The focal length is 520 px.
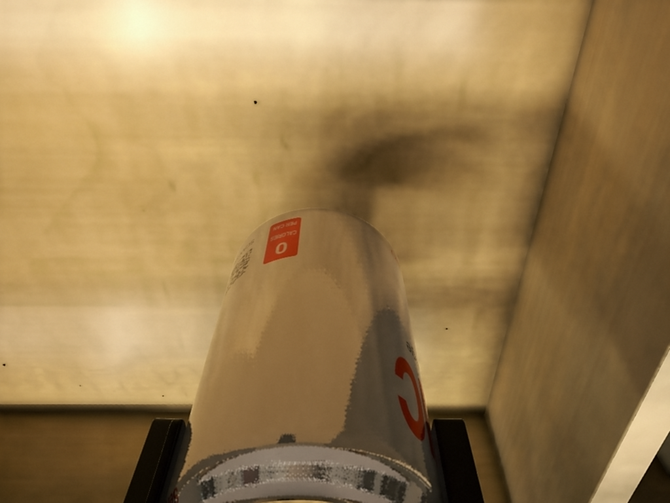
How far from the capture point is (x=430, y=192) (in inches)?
8.21

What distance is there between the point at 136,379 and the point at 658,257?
0.786 feet

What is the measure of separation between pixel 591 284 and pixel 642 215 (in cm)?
3.4

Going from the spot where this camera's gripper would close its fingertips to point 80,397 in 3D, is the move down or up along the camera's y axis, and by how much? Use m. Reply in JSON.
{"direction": "down", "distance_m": 0.034}

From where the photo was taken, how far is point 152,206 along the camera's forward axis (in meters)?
0.212

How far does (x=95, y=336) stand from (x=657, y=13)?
254 mm

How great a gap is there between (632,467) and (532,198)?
0.101m

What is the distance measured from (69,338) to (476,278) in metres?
0.195

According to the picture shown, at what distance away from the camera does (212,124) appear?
19.2cm

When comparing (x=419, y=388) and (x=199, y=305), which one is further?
(x=199, y=305)

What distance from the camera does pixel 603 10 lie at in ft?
0.531

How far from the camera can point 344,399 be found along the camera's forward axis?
0.100 m

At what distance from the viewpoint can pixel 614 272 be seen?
0.507 feet

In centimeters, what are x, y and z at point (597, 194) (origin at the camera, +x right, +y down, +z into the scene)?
(8.3, -1.8, 16.5)

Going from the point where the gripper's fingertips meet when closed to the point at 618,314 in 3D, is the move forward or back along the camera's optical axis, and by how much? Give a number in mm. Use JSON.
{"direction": "forward", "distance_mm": 24}

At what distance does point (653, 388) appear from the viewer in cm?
13.8

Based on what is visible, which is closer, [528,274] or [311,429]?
[311,429]

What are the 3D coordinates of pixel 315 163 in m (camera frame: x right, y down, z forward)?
(-0.007, -0.034, 0.201)

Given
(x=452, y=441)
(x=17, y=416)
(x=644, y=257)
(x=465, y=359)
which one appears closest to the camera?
(x=452, y=441)

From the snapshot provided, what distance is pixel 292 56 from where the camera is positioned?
7.04 inches

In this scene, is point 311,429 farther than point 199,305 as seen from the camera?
No

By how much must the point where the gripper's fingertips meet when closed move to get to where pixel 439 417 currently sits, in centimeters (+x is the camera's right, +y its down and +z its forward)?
(6.3, 4.6, 15.5)

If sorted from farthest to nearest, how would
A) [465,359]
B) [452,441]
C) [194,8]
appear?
[465,359] → [194,8] → [452,441]

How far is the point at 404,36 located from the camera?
6.89 inches

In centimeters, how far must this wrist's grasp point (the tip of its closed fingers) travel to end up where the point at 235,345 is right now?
3.0

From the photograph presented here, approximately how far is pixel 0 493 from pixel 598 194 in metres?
0.286

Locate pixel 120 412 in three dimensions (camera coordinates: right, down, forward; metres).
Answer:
(-0.117, 0.088, 0.285)
